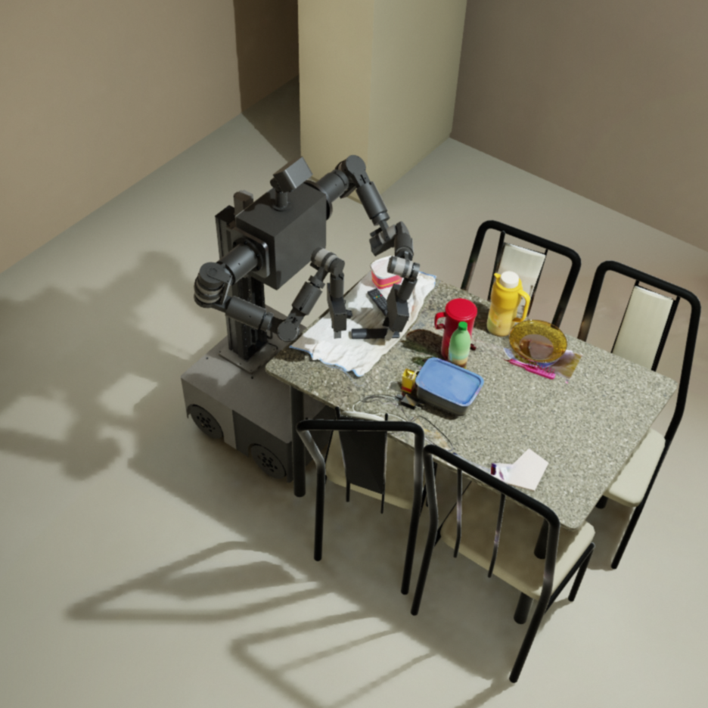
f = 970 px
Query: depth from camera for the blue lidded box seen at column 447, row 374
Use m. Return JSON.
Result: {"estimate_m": 3.31}
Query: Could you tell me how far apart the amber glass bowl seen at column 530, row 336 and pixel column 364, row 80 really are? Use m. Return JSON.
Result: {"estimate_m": 1.79}
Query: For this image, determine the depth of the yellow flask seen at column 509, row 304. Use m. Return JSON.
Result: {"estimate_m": 3.41}
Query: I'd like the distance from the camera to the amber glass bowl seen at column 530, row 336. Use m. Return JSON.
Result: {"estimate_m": 3.54}
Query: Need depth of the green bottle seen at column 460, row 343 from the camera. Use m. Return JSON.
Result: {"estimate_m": 3.26}
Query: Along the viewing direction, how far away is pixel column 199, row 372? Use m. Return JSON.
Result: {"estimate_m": 3.99}
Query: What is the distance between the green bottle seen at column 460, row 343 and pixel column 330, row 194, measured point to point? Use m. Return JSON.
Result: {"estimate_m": 0.73}
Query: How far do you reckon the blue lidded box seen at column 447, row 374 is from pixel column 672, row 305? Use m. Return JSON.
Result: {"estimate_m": 0.83}
